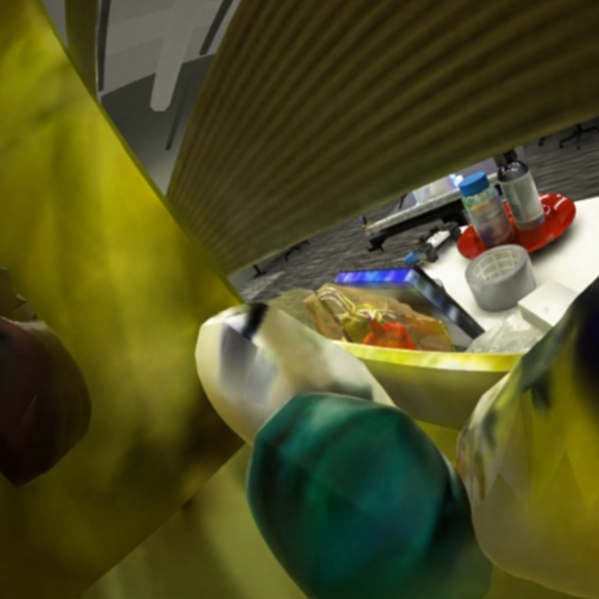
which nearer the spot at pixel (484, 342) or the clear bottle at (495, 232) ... The spot at pixel (484, 342)
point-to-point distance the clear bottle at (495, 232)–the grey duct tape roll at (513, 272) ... 177mm
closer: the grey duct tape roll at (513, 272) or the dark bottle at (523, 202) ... The grey duct tape roll
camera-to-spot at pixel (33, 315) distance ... 84mm
